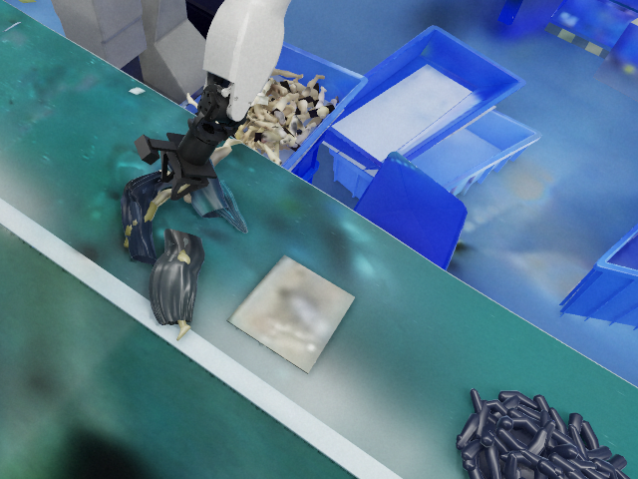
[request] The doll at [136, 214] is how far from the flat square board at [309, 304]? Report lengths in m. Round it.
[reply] distance from the flat square board at [309, 304] to the doll at [136, 214] is roughly 0.4 meters
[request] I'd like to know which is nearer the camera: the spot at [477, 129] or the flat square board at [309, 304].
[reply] Out of the spot at [477, 129] and the flat square board at [309, 304], closest to the camera is the flat square board at [309, 304].
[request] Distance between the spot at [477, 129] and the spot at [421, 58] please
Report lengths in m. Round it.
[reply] Measured in 3D, the distance from the spot at [477, 129] to the spot at [421, 58] is 0.4 meters.
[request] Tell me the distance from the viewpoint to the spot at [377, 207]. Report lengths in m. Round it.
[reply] Measured from the camera, the spot at [377, 207] is 1.5 meters away.
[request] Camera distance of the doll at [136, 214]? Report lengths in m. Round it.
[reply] From the lens, the doll at [136, 214] is about 1.0 meters away.
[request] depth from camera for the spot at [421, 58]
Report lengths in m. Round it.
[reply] The camera's distance to the spot at [421, 58] comes out to 2.3 meters.
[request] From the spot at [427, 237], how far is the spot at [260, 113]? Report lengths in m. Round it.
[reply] Taking depth into account, the spot at [427, 237] and the spot at [260, 113] are 0.6 meters apart.
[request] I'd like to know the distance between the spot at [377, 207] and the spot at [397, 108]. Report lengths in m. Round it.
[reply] The straight-line distance between the spot at [377, 207] and the spot at [397, 108] is 0.8 meters.
